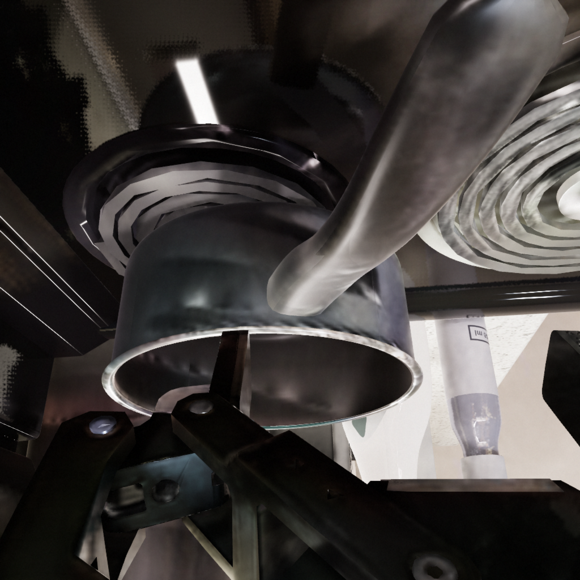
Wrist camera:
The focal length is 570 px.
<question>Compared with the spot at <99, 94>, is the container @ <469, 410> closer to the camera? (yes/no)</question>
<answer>No</answer>
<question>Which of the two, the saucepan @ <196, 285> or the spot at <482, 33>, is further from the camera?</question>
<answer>The saucepan @ <196, 285></answer>
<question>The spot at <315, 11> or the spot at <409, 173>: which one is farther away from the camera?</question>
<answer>The spot at <315, 11></answer>
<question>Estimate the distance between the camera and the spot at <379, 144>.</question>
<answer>Around 135 mm</answer>
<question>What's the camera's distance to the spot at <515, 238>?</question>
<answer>Around 363 mm</answer>
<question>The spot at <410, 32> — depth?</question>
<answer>Around 241 mm</answer>
